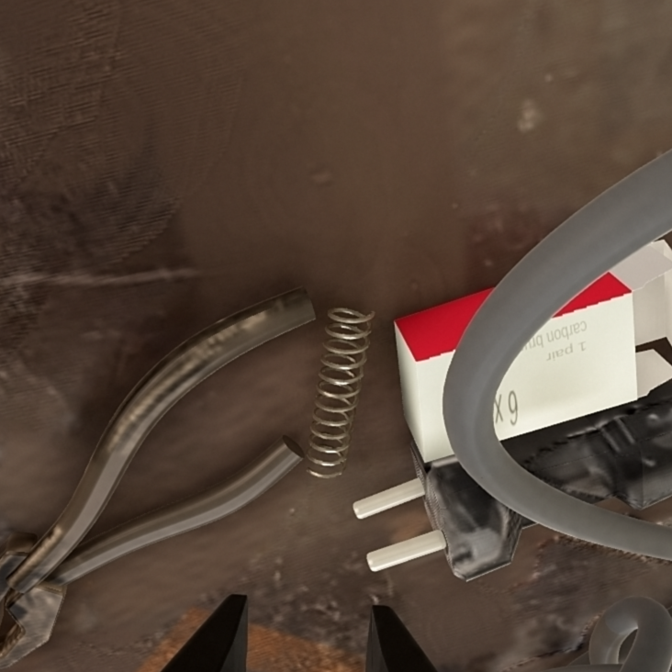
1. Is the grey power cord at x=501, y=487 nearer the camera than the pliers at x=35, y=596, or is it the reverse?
The grey power cord
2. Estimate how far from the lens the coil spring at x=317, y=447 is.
167 mm
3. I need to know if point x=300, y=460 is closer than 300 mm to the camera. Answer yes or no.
Yes
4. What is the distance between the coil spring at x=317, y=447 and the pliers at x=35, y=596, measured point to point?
87 mm
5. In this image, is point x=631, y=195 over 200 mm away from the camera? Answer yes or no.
No
